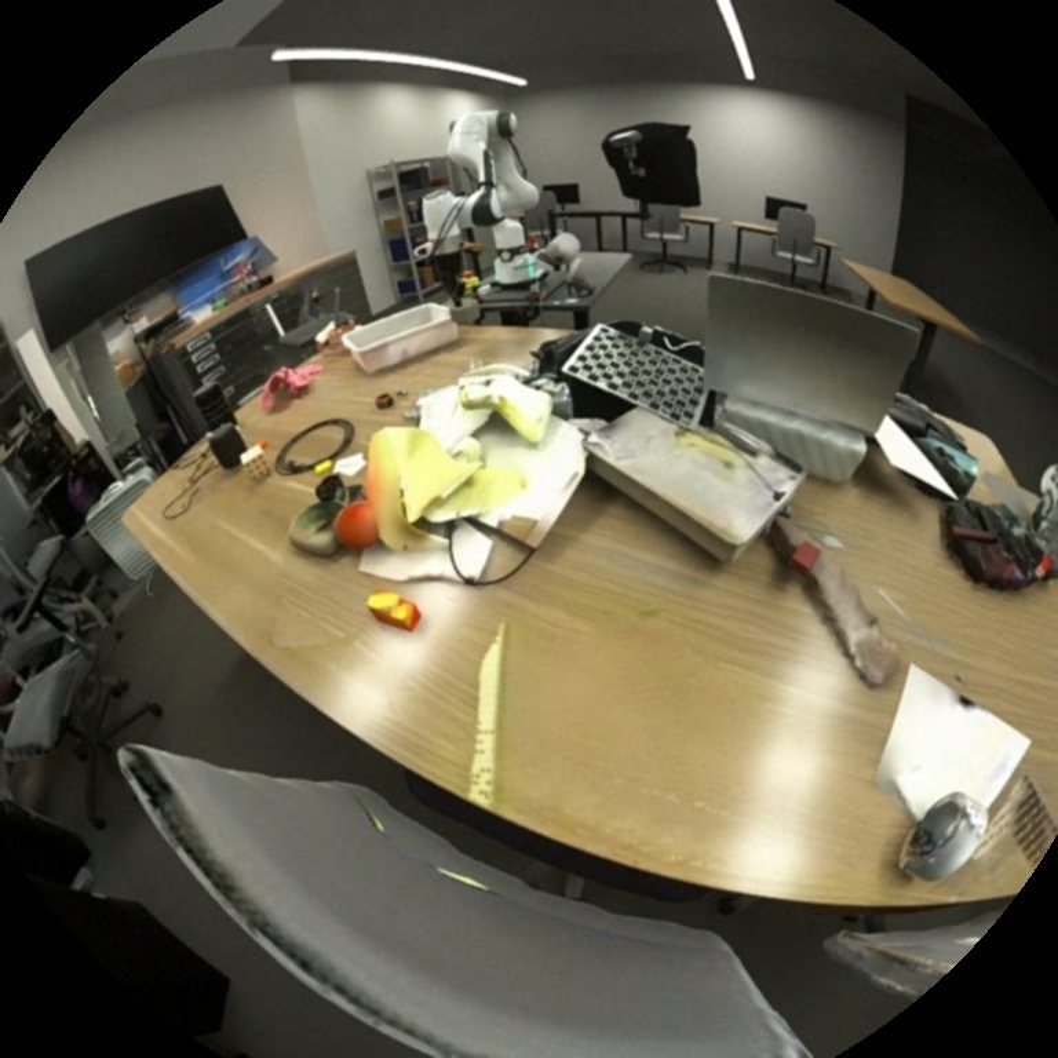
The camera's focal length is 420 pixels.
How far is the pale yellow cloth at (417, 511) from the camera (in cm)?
65.7
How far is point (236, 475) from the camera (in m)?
0.88
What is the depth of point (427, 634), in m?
0.53
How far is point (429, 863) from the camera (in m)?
0.33
